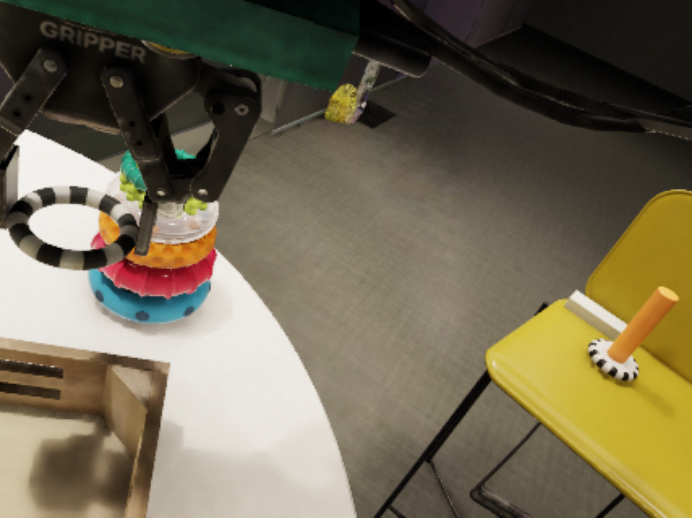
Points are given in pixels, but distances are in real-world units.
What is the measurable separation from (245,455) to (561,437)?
0.78 meters

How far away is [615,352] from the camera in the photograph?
1.21 meters

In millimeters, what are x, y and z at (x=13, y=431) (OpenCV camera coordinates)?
(-205, 106, 378)

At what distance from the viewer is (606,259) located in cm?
136.2

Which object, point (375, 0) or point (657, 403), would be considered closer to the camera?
point (375, 0)

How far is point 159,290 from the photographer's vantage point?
45.9 cm

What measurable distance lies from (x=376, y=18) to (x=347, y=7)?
1.8 cm

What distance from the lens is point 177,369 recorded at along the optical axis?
0.46 m

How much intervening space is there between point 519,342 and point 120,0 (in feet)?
3.74

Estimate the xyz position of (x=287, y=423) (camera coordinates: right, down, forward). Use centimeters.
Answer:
(-4.4, 12.2, 45.8)

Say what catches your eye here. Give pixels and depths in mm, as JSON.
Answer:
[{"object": "stacking post", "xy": [615, 353], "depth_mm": 1209}, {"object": "white block", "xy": [590, 308], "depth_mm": 1340}]

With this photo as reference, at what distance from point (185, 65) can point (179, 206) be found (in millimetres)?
74

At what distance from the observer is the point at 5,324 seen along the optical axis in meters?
0.44

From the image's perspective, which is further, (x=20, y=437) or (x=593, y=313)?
(x=593, y=313)

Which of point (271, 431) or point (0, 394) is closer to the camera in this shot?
point (0, 394)

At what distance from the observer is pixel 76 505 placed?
1.168ft

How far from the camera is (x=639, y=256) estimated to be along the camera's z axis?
132.4cm

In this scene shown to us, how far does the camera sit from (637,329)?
3.838 ft
